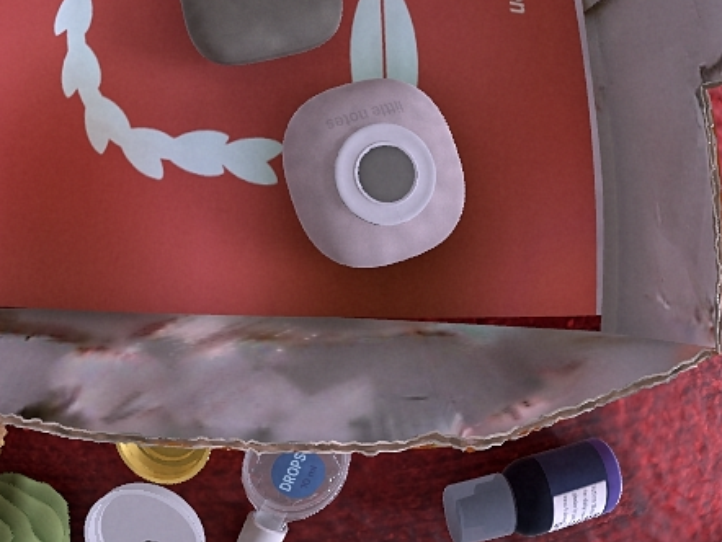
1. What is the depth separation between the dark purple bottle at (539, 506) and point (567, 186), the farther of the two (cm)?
2.6
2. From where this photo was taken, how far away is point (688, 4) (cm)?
12.5
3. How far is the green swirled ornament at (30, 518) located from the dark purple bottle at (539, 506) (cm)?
16.4
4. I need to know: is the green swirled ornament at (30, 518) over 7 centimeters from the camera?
Yes
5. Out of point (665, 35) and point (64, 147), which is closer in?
point (665, 35)
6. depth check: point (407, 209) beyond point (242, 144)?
No
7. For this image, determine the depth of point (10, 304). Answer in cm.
15.8
